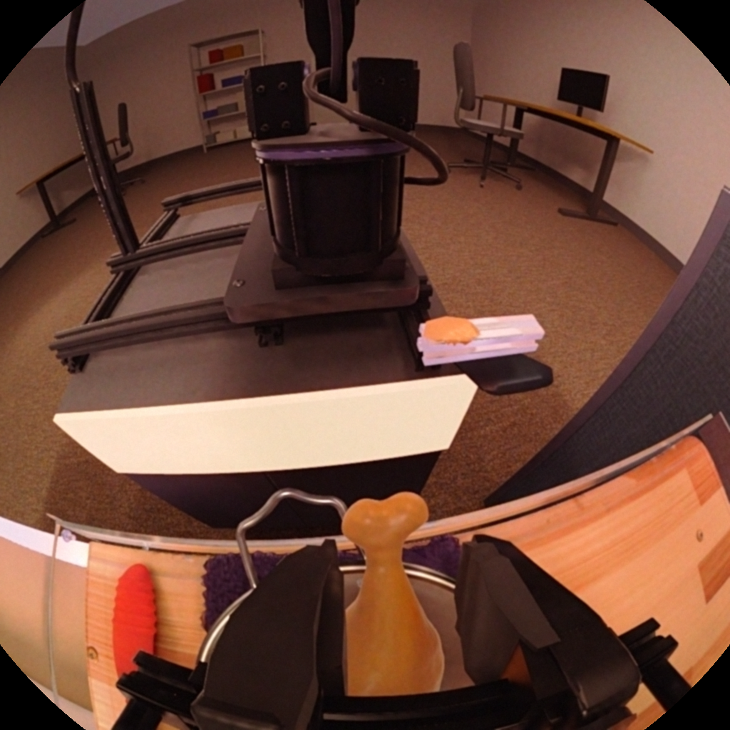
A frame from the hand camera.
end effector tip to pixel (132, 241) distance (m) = 0.41
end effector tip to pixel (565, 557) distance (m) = 0.10
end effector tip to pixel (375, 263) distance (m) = 0.17
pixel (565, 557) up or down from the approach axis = down
